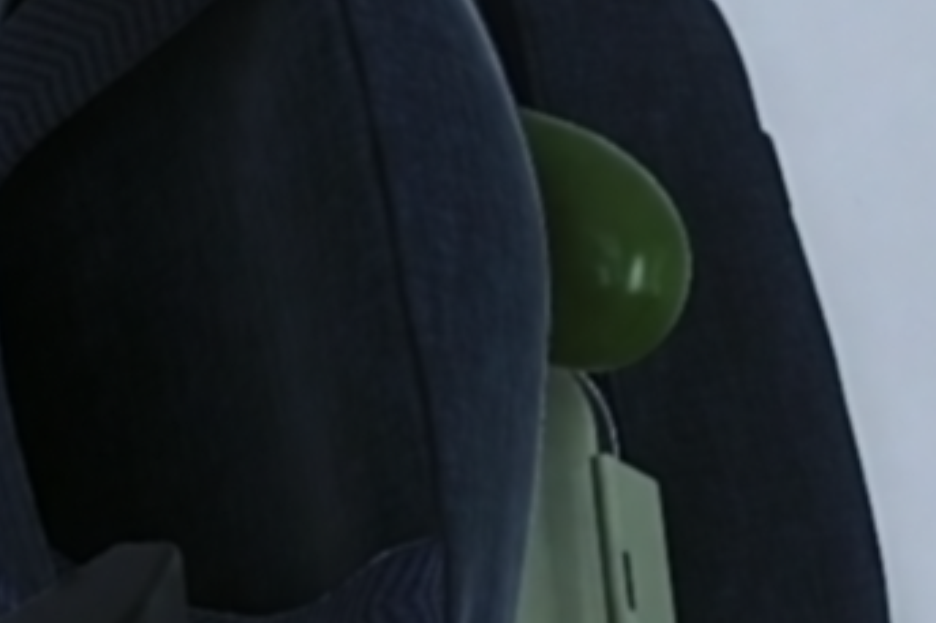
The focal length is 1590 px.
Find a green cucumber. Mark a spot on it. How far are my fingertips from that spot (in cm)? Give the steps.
Where the fingertips would meet: at (581, 598), depth ≈ 11.2 cm
Green cucumber: at (619, 265), depth ≈ 24.6 cm
Forward = object depth − fingertip depth = 24.6 − 11.2 = 13.4 cm
Right of the fingertips ≈ 1.5 cm
Down from the fingertips ≈ -3.5 cm
Straight-line distance = √(forward² + right² + down²) = √(13.4² + 1.5² + (-3.5)²) = 13.9 cm
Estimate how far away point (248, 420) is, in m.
0.236
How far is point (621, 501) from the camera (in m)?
0.274
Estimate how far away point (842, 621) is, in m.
0.293
